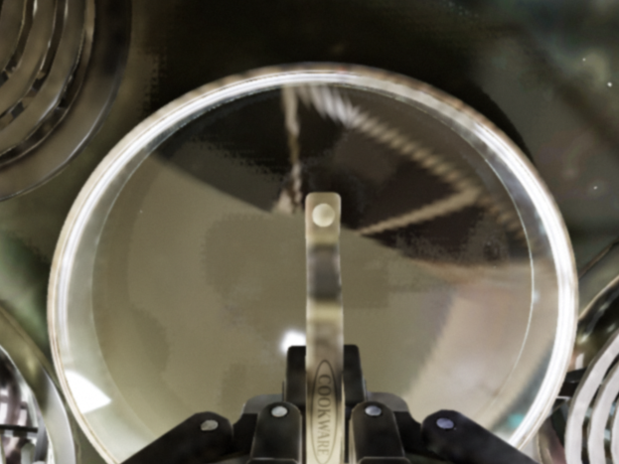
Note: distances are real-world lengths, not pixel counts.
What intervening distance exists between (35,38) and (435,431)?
20.9cm

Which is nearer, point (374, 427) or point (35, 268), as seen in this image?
point (374, 427)

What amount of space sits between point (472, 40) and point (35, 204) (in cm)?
21.5

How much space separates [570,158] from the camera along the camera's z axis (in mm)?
210

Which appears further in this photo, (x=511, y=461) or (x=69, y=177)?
(x=69, y=177)

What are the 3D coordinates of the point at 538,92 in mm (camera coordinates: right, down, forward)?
(103, -63, 203)

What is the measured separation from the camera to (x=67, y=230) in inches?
7.12

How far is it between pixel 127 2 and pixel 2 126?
97 mm

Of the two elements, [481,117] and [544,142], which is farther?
[544,142]

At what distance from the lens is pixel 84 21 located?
188 mm

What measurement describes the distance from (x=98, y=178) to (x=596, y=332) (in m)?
0.28

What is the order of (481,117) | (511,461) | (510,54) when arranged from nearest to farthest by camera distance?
1. (511,461)
2. (481,117)
3. (510,54)

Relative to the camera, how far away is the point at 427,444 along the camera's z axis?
0.377 feet

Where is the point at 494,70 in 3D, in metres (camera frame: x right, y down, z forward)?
(0.082, -0.072, 0.201)

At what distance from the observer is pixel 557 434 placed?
27.2cm

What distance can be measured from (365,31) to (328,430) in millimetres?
162

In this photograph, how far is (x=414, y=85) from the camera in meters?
0.17

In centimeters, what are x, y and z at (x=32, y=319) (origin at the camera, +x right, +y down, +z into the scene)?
(-14.0, 4.4, 23.1)

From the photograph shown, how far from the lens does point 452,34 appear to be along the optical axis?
19.8cm

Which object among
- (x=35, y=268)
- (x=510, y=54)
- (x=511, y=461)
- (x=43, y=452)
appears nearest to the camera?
(x=511, y=461)

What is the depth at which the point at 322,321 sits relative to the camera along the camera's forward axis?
146 mm

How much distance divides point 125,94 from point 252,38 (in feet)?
0.20

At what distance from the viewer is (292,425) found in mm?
117
